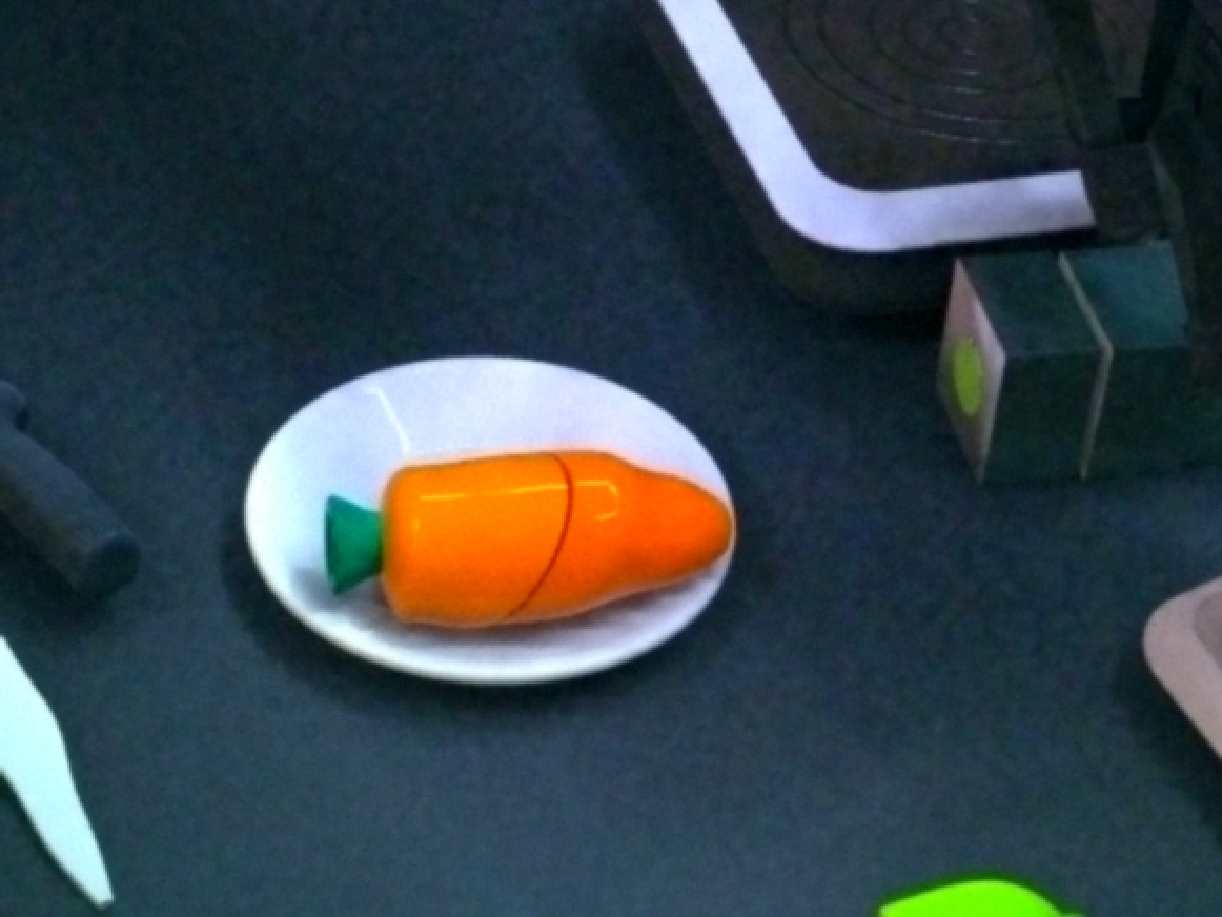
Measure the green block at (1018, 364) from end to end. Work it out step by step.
True size ≈ 5.0 cm
Endpoints: (1011, 254), (1026, 483)
Size in pixels = √((1026 − 1011)² + (483 − 254)²) = 229 px
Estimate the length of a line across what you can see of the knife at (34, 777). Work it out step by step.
True size ≈ 1.1 cm
Endpoints: (10, 785), (69, 766)
Size in pixels = √((69 − 10)² + (785 − 766)²) = 62 px
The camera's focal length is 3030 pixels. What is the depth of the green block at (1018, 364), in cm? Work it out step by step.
Depth = focal length × true size ÷ size in pixels = 3030 × 5.0 ÷ 229 = 66.2 cm
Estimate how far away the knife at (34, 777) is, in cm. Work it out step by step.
Depth = focal length × true size ÷ size in pixels = 3030 × 1.1 ÷ 62 = 53.8 cm
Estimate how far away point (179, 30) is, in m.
0.773
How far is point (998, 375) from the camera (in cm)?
64.1
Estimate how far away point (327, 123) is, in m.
0.747
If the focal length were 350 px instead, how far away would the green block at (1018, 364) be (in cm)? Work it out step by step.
Depth = focal length × true size ÷ size in pixels = 350 × 5.0 ÷ 229 = 7.6 cm
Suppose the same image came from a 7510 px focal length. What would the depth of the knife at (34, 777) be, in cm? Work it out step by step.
Depth = focal length × true size ÷ size in pixels = 7510 × 1.1 ÷ 62 = 133.2 cm
